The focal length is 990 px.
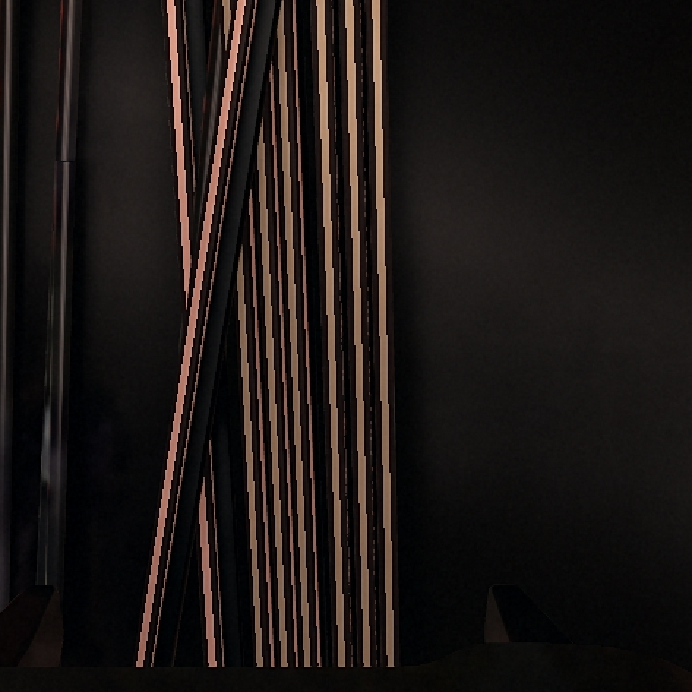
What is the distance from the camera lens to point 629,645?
0.19m

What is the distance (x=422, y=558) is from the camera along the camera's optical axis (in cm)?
19.2

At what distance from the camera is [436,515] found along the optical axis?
19.1 centimetres

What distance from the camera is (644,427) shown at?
18.6 centimetres

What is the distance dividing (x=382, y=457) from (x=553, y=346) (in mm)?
38

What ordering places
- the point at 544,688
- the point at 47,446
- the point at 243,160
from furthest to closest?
the point at 47,446 > the point at 243,160 > the point at 544,688

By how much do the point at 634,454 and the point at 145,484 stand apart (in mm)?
91

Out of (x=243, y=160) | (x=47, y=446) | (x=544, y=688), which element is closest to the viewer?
(x=544, y=688)

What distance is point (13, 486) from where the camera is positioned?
0.613 feet

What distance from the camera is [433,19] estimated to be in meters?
0.17

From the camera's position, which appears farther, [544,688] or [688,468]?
[688,468]

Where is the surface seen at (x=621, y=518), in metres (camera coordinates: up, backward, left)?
(-0.032, -0.189, -0.051)

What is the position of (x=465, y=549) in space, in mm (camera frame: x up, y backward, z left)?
(-39, -191, -23)

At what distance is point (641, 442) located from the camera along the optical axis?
0.611ft

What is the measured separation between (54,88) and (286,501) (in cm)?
8.4

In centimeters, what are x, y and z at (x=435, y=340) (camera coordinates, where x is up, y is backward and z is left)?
(0.1, -18.3, -1.6)

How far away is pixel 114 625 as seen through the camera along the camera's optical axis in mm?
194

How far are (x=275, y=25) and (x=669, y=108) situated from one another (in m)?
0.07

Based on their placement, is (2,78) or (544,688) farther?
(2,78)

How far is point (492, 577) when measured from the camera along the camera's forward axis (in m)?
0.19

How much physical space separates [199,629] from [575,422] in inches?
3.25

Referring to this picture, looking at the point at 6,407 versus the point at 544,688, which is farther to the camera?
the point at 6,407

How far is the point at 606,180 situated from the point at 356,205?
4.7cm
